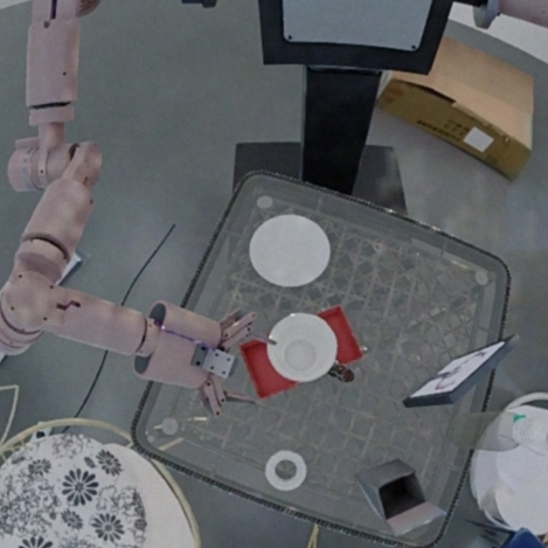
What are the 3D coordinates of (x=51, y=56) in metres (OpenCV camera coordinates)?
(-0.280, -0.300, 0.377)

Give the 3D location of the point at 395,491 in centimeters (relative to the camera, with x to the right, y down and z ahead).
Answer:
(22.1, 37.4, 55.5)

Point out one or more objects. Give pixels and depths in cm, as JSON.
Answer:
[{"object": "floral round cushion", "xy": [73, 538], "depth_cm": 62.9}, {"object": "white tape roll", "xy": [300, 463], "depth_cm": 56.0}, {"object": "white cup", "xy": [306, 339], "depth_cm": 64.8}]

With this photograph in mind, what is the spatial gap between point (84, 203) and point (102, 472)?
67.1 centimetres

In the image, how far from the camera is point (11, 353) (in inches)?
12.96

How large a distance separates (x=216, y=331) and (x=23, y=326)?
0.220m

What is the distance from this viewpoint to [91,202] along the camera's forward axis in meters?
0.433

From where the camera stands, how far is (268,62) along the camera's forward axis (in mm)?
578

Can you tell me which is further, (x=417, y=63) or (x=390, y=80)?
(x=390, y=80)

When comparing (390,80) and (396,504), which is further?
(390,80)

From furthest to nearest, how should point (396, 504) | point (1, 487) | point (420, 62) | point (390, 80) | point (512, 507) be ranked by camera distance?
1. point (390, 80)
2. point (512, 507)
3. point (1, 487)
4. point (420, 62)
5. point (396, 504)

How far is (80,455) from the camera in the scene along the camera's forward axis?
2.417ft

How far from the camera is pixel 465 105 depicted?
1.519 metres

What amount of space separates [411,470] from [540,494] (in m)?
0.824

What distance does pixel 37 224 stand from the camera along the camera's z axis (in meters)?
0.353

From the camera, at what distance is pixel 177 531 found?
0.717 metres

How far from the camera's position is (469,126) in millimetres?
1535

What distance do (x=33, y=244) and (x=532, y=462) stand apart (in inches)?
52.50
